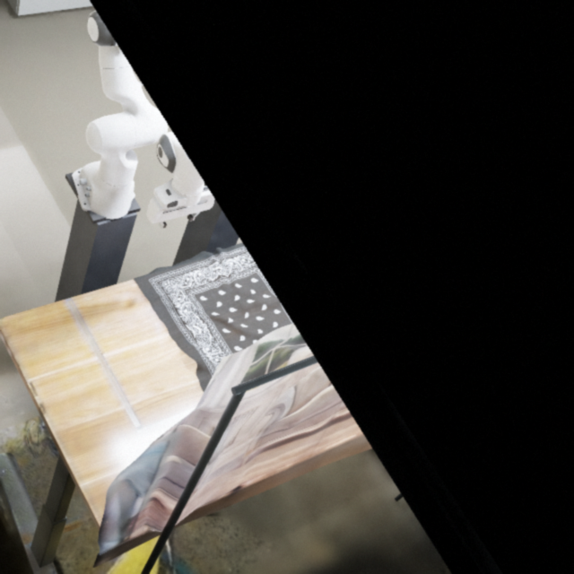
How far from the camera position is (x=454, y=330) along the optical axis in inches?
53.68

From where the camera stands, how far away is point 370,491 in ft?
13.379

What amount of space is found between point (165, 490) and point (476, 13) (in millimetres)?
1420

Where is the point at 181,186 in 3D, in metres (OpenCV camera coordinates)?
(-0.287, -0.272, 2.856)

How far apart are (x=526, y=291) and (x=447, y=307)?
135mm

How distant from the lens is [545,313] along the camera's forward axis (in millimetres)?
1432

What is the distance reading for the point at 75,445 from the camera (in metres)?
2.860

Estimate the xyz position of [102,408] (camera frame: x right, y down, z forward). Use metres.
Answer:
(-0.519, 0.342, 2.950)

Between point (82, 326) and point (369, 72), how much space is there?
1.698 m

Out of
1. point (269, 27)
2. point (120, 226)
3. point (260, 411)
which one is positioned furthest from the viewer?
point (120, 226)

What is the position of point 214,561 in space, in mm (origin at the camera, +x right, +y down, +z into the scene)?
(-256, 975, 3717)

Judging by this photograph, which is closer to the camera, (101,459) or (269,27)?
(269,27)

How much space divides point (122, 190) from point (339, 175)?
6.237ft

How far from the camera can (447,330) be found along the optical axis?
136.0cm

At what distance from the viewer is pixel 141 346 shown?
3.109 metres

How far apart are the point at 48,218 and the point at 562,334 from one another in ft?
10.790

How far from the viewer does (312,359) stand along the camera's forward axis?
223.5 cm

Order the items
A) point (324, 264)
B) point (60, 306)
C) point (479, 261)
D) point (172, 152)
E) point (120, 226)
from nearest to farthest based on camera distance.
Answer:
point (324, 264) < point (479, 261) < point (172, 152) < point (60, 306) < point (120, 226)

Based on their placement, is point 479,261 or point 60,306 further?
point 60,306

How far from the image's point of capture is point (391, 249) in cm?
141.5

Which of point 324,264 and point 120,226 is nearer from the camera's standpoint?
point 324,264

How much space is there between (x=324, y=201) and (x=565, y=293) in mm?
363

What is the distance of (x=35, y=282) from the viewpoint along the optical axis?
4182 millimetres
